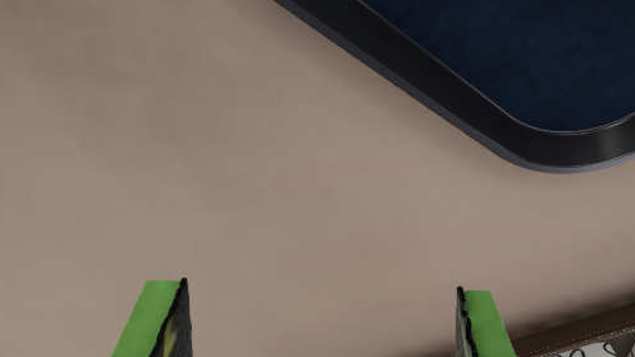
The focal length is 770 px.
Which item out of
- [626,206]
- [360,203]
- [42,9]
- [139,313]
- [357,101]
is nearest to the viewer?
[139,313]

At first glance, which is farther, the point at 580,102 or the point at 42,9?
the point at 580,102

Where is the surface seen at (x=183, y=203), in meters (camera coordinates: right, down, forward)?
(-0.058, 0.011, 0.333)

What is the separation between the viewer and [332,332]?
40.0cm

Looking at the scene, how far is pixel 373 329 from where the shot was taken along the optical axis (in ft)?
1.323

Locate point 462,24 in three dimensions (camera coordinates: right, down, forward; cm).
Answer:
(5.4, -5.7, 28.5)

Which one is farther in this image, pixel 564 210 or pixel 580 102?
pixel 564 210

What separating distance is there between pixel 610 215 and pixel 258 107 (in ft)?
0.611

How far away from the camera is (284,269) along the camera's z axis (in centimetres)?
36.6

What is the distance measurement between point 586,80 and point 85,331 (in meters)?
0.255

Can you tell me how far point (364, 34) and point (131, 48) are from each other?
8.6 cm

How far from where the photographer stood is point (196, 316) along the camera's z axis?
377mm

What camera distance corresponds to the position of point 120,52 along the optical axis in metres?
0.285

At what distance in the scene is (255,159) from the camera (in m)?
0.324

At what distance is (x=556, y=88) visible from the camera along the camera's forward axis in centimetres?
30.9

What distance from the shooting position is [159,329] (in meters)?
0.127

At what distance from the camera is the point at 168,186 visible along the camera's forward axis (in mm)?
326

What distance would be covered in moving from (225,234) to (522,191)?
138mm

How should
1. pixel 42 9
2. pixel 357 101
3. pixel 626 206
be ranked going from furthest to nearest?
pixel 626 206
pixel 357 101
pixel 42 9

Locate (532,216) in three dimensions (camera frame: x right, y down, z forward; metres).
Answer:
(0.103, 0.018, 0.369)

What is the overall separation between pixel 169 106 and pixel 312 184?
7.3 cm

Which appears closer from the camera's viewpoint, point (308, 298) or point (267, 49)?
point (267, 49)

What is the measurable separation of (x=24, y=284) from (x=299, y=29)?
0.173m
